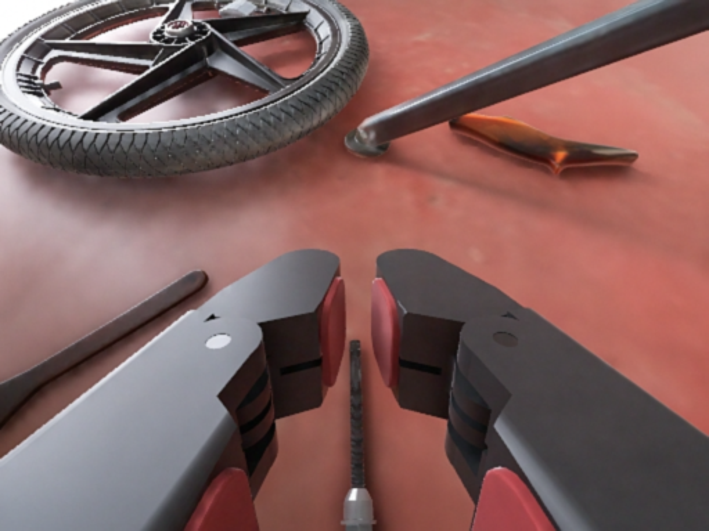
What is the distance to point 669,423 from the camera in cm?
6.3

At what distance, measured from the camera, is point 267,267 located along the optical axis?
0.127m

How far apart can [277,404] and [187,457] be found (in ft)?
0.175

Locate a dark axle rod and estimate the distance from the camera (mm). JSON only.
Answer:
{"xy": [362, 522], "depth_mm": 188}

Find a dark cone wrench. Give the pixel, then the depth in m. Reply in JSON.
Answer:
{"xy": [154, 309], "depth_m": 0.278}

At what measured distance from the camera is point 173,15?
52.3 centimetres

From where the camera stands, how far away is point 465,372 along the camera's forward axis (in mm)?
85

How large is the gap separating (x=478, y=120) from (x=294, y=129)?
212mm

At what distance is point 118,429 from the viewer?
6.3 centimetres

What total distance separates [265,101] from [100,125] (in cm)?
16.5

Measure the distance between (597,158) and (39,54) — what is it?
27.49 inches

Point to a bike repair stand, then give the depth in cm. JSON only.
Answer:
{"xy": [615, 39], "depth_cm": 23.2}

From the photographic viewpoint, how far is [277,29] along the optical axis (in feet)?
1.693

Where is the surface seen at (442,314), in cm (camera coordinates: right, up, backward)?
(2.5, -1.4, -9.9)

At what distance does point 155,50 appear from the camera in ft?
1.464

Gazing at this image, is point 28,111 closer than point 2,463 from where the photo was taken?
No

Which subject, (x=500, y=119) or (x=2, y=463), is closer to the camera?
(x=2, y=463)

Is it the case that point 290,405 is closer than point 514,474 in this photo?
No

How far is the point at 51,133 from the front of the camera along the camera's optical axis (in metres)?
0.332

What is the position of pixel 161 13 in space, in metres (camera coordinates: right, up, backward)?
(-0.324, 0.424, -0.584)
